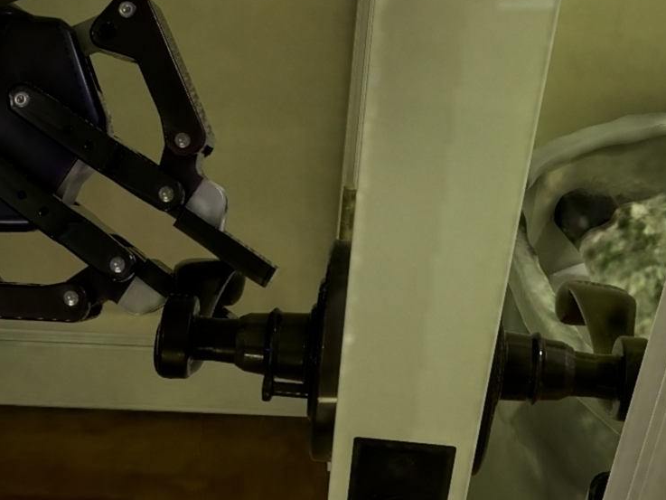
What's the distance from my viewpoint to the white door at <409, 372>? [mm]
328 mm.
Is it more than 2000 mm from the camera to point <109, 452>? Reply YES or NO.
NO.
Depth reading at point <558, 157>? [mm]
1255 mm.
Compute the depth of point <355, 420> in camera coordinates. [mm]
339 mm.
